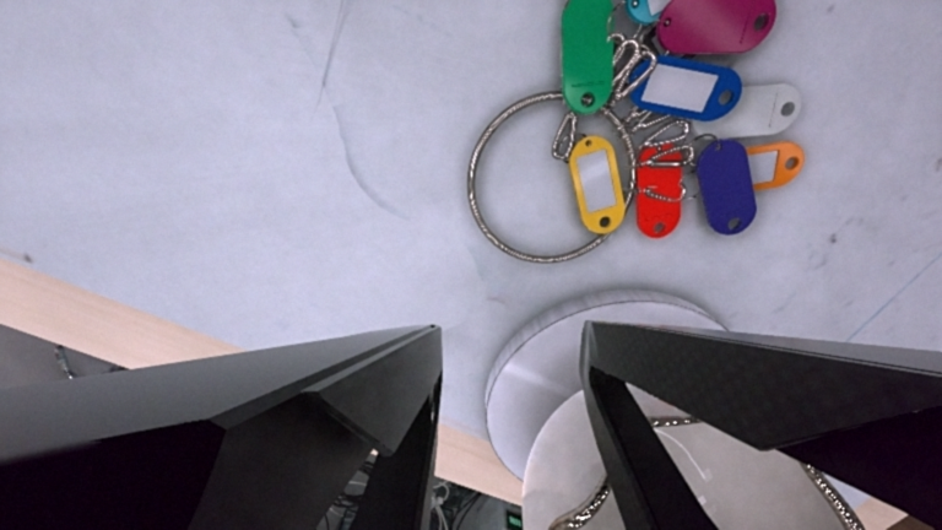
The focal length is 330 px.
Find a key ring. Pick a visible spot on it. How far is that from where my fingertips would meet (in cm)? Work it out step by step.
Where the fingertips would meet: pixel (513, 357), depth ~ 7.6 cm
Key ring: pixel (697, 91), depth ~ 15.0 cm
Forward = object depth - fingertip depth = 15.0 - 7.6 = 7.4 cm
Right of the fingertips ~ 9.2 cm
Down from the fingertips ~ -9.9 cm
Distance = sqrt(forward**2 + right**2 + down**2) = sqrt(7.4**2 + 9.2**2 + (-9.9)**2) = 15.4 cm
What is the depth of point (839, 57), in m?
0.150
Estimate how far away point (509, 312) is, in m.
0.201
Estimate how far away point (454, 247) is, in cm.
18.6
